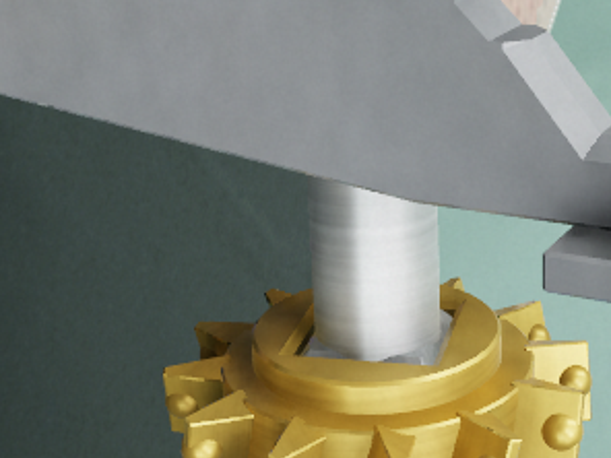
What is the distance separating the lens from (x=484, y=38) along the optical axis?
9.2 cm

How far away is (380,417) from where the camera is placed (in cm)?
14.0

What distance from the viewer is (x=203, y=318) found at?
42.5 centimetres

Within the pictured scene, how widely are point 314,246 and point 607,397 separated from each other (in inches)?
25.02

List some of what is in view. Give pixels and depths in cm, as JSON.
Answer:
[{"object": "gear", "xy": [238, 403], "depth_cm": 14.5}]

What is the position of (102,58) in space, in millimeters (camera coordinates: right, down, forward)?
(-17, -14, 111)

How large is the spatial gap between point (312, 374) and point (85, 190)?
0.769 ft

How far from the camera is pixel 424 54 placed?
0.311 ft

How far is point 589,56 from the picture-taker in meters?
0.883

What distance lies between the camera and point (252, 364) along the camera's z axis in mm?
153

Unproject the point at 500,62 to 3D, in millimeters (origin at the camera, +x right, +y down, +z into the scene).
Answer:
(13, -11, 92)

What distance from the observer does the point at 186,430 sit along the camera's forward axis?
143 mm

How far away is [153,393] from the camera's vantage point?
40.8 cm

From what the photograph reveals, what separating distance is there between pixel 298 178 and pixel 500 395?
1.057ft
